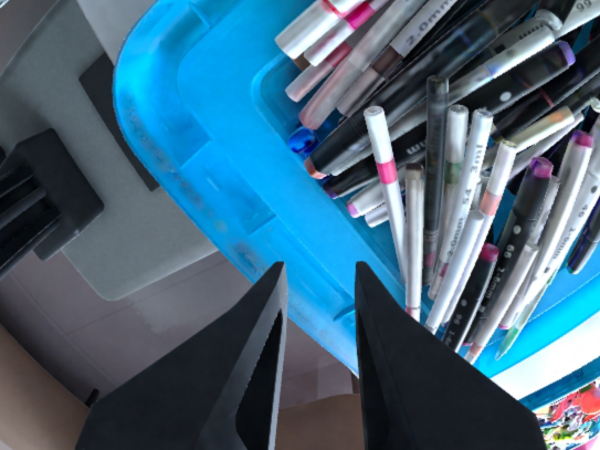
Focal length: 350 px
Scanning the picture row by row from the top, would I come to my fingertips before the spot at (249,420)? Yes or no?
Yes
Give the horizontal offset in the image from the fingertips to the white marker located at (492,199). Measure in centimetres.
8.7 cm right
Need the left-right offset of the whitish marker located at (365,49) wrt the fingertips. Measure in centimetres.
1.9 cm right
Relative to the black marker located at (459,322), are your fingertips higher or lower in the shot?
Higher
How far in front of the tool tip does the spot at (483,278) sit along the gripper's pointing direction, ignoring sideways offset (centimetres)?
Approximately 6.3 cm
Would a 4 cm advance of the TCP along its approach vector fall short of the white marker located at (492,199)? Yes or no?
Yes
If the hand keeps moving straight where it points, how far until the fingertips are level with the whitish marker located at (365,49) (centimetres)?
Approximately 8.4 cm
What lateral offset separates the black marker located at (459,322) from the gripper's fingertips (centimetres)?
9.3 cm right
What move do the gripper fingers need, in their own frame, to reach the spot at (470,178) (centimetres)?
7.0 cm right / 0.5 cm up / 6.0 cm forward
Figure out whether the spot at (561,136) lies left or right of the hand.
Right
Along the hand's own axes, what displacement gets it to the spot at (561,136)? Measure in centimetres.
12.9 cm right / 2.5 cm up / 7.3 cm forward
